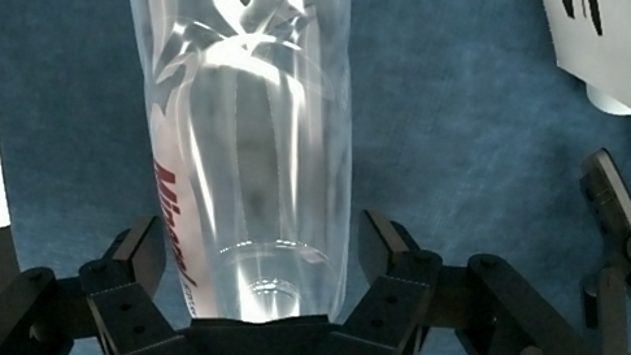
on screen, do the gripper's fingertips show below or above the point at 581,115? below
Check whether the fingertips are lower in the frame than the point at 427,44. yes
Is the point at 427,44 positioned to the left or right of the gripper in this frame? right
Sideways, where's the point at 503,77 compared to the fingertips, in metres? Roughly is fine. right by 0.10 metres
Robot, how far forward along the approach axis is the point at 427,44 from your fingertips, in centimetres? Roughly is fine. 1 centimetre
